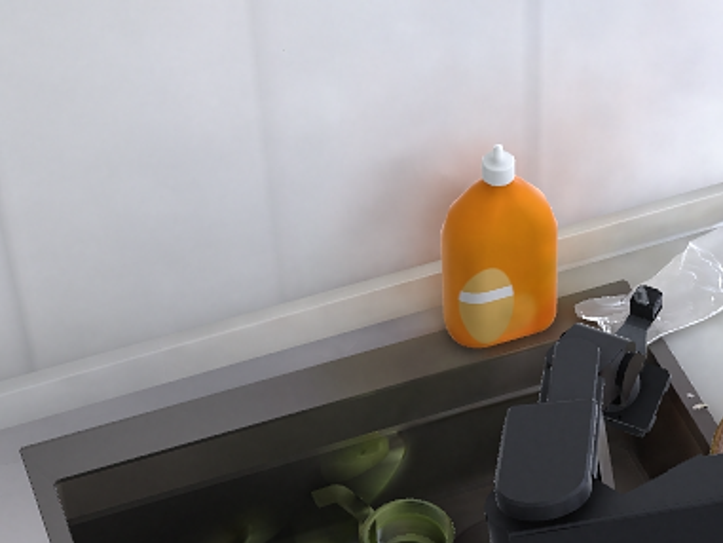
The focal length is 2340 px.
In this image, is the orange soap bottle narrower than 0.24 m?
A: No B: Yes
B
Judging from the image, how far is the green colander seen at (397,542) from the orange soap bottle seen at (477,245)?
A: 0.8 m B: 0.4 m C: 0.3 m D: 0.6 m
B
